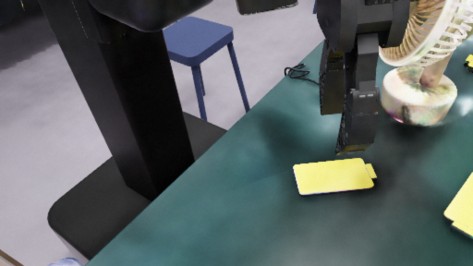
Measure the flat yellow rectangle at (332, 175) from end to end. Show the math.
Real span ≈ 10.3 cm
Opposite edges: (296, 180), (374, 171)
Span in pixels = √((374 - 296)² + (180 - 171)²) = 79 px
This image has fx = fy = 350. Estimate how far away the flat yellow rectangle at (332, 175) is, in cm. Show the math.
Distance = focal length · real span / span in pixels = 350 · 10.3 / 79 = 45.6 cm
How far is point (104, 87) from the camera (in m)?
0.729
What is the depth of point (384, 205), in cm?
43.3
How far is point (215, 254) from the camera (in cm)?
40.5
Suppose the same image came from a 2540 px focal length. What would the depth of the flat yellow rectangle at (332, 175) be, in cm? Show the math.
Distance = focal length · real span / span in pixels = 2540 · 10.3 / 79 = 331.2 cm
